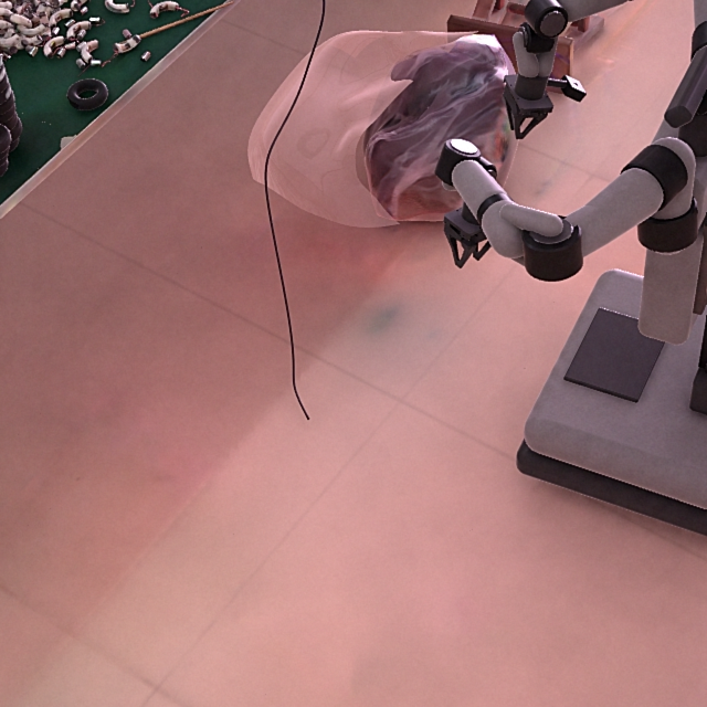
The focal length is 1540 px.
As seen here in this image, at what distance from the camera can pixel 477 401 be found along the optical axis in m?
3.188

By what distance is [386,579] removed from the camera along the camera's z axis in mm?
2926

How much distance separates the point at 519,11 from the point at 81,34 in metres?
1.493

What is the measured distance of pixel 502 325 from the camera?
3.319 meters

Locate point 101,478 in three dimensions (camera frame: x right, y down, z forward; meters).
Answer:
(-0.514, 0.255, 3.125)

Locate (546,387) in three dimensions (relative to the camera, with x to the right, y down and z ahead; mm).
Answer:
(372, 65, 2966)

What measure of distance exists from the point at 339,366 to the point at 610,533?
0.690 m

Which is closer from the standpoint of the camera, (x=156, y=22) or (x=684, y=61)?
(x=156, y=22)

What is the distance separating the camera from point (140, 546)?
301.3cm

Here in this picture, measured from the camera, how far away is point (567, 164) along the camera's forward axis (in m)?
3.630

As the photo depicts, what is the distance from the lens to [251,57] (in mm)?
3964

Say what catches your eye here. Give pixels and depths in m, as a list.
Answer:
- black ring (86, 86): 2.754 m

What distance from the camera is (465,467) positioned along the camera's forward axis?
3082 mm

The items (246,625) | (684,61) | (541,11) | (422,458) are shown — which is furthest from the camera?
(684,61)

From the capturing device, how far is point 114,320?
3403mm

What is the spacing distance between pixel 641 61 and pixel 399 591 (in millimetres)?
1642

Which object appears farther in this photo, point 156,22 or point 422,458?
point 422,458

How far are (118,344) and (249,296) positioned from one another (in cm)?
30.7
